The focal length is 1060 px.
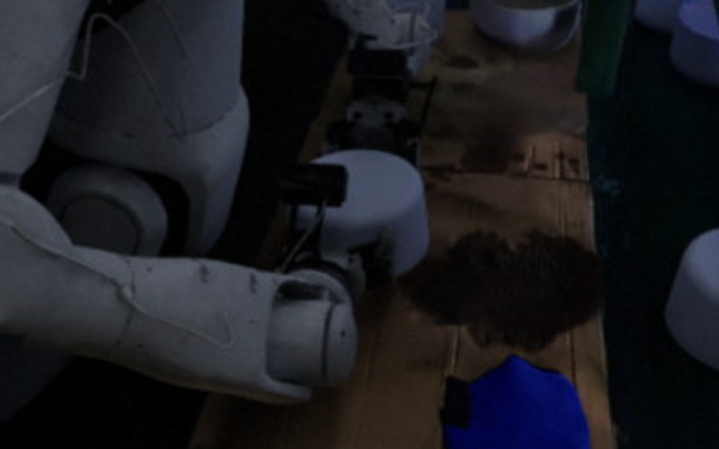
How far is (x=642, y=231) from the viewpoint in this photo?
1292 millimetres

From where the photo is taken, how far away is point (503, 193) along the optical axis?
132.9 centimetres

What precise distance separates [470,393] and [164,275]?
1.164 feet

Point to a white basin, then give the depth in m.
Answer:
(534, 2), 1.665 m

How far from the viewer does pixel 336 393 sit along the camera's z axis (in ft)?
3.450

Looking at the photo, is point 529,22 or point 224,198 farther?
point 529,22

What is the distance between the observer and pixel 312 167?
1.050 metres

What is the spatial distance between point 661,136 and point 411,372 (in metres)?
0.604

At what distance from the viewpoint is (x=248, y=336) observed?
86.3cm

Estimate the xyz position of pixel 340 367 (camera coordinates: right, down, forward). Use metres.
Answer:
(-0.017, 0.123, 0.915)

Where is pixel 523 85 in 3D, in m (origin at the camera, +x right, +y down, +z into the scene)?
(0.239, -0.203, 1.556)

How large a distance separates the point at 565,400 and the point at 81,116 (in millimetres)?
561

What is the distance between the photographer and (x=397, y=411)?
1.029 meters

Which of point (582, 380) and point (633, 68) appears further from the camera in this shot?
point (633, 68)

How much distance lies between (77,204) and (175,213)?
11.2cm

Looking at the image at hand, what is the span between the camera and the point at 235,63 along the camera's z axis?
1129 mm

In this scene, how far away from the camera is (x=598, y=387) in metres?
1.057

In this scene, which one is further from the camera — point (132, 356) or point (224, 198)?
point (224, 198)
